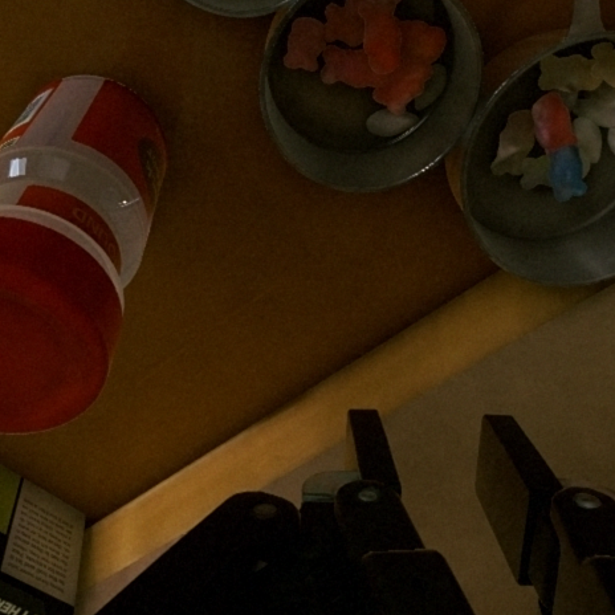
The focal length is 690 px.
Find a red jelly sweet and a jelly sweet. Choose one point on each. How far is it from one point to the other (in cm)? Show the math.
Red jelly sweet: at (419, 69), depth ≈ 24.0 cm
Jelly sweet: at (517, 131), depth ≈ 25.1 cm
Gap across the image ≈ 4.2 cm
Depth gap = 25.1 - 24.0 = 1.1 cm
Straight-line distance = sqrt(gap across the image^2 + depth gap^2) = sqrt(4.2^2 + 1.1^2) = 4.3 cm
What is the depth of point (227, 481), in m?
0.335
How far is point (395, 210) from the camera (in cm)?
28.4
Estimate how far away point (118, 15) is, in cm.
23.6
